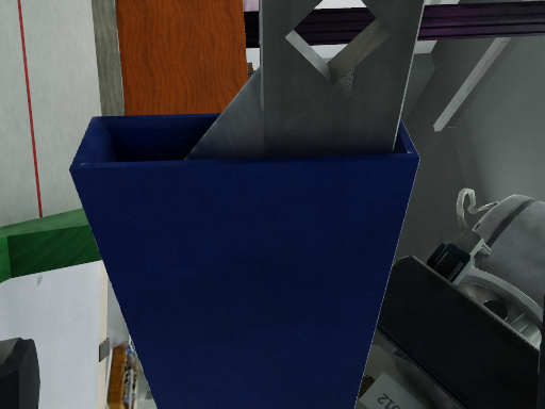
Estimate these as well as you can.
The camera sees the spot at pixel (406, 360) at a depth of 0.243 m.
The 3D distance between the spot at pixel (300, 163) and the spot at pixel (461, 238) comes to 0.133 m.
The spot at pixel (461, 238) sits 0.179 m from the camera.
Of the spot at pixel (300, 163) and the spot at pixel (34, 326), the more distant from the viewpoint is the spot at pixel (34, 326).
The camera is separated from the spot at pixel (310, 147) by 0.068 m.
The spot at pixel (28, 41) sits 0.197 m from the camera.
